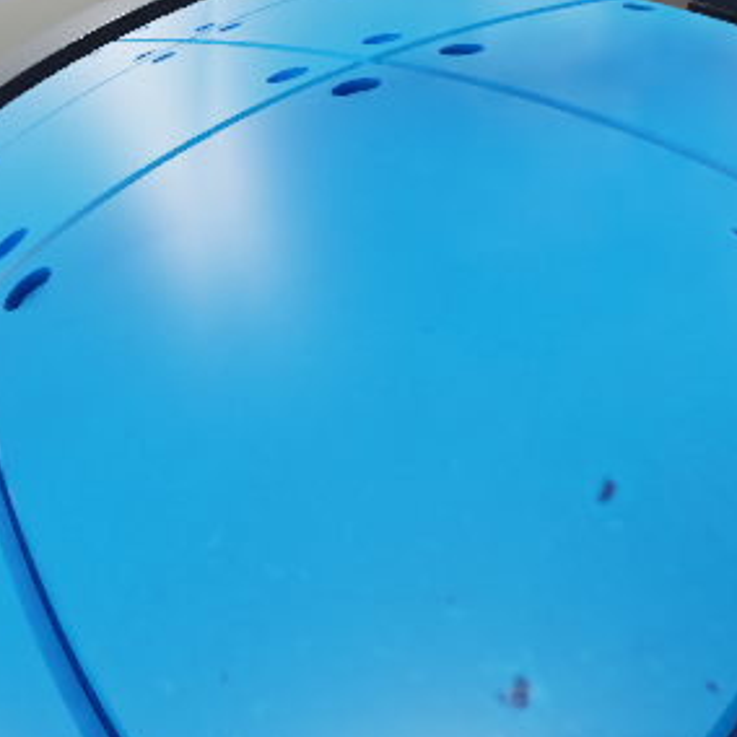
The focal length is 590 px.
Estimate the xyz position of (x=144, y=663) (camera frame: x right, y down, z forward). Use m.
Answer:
(-0.087, 0.097, 0.184)

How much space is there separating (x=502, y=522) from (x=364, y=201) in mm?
225

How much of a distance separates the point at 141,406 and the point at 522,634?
203 millimetres

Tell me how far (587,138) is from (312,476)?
0.29 meters

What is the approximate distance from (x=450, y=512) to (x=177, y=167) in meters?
0.40

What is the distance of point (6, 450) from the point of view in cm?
28.4

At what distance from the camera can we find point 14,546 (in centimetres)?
24.5

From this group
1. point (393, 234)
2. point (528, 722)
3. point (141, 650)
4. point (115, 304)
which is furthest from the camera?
point (115, 304)

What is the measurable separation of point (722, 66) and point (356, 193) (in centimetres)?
40.0

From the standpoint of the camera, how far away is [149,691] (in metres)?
0.18

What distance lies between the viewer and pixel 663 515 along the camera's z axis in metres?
0.17

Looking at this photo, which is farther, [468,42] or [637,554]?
[468,42]

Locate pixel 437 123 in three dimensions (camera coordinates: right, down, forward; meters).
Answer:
(0.040, -0.181, 0.408)

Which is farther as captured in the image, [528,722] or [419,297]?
[419,297]

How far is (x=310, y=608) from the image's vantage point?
0.18 m

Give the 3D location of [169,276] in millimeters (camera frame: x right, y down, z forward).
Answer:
(-121, -58, 343)

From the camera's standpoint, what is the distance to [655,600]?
154mm

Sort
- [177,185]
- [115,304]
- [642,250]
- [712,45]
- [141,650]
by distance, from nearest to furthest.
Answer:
1. [141,650]
2. [642,250]
3. [115,304]
4. [177,185]
5. [712,45]

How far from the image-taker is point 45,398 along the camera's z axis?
0.989 feet

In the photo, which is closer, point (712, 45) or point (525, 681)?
point (525, 681)

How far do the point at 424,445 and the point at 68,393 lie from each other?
205 millimetres

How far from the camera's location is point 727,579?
0.495 feet

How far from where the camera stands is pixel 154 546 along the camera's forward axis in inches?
8.50
